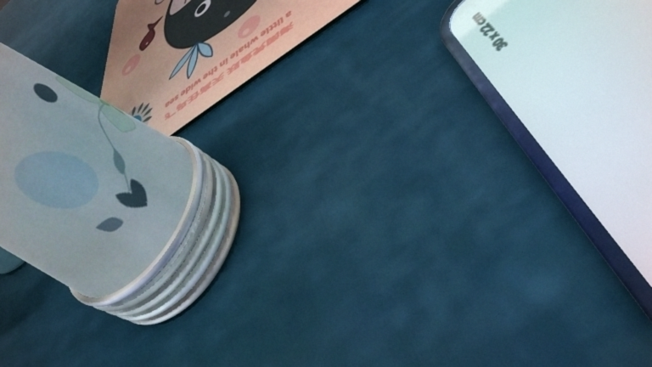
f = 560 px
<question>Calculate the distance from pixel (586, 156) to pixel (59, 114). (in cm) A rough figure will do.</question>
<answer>15 cm</answer>
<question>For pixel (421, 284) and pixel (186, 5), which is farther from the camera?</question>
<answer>pixel (186, 5)</answer>
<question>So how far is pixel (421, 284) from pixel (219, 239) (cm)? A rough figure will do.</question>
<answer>8 cm</answer>
